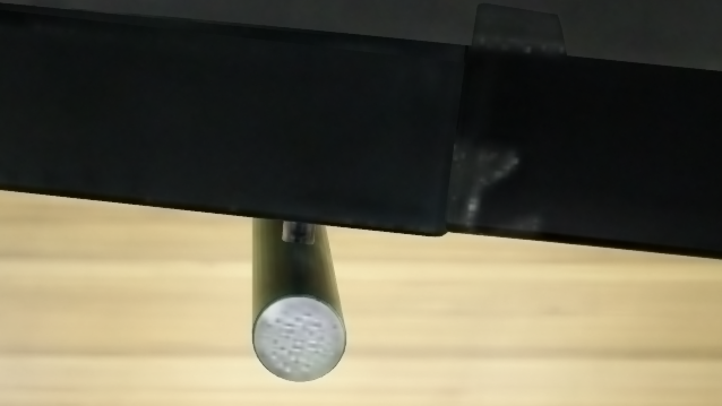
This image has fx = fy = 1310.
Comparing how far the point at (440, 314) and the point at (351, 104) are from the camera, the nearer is the point at (351, 104).
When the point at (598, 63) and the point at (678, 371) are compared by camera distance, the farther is the point at (678, 371).
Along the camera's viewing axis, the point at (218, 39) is 170 mm out.
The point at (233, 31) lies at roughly 170 mm from the camera.
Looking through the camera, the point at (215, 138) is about 174 mm away.
